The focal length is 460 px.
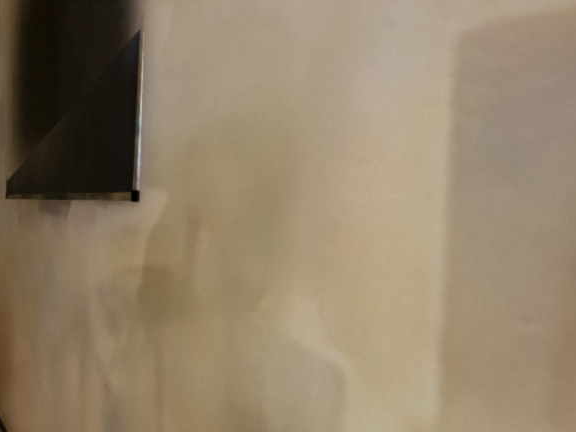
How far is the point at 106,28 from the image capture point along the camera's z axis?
1.048m

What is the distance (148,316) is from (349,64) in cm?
61.8

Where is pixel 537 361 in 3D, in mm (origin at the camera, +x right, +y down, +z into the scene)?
(197, 115, 369)

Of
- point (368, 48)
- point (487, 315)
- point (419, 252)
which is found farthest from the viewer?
point (368, 48)

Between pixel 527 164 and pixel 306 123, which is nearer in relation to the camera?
pixel 527 164

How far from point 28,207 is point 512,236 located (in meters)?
1.602

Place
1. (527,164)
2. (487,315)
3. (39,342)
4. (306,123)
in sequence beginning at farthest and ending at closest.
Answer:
1. (39,342)
2. (306,123)
3. (487,315)
4. (527,164)

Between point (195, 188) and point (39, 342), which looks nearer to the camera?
point (195, 188)

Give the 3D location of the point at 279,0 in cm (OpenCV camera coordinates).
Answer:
(-1.1, -27.9, 60.2)

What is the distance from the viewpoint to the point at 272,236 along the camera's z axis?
61.2cm

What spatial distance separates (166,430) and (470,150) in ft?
2.364

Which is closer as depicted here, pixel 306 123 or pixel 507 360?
pixel 507 360

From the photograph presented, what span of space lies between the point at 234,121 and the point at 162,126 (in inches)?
8.95

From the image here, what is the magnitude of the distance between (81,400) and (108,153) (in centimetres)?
63.5

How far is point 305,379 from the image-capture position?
0.566 meters

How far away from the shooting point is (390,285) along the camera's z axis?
47.3 centimetres

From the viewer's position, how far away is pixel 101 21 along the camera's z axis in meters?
1.071

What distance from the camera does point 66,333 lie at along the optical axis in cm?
126.6

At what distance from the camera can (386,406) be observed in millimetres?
477

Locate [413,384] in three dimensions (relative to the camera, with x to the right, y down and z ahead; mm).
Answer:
(122, 164, 453)

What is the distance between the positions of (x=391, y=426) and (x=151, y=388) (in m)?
0.557

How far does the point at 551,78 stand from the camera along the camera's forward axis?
0.361 meters

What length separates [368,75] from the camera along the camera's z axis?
0.494 m
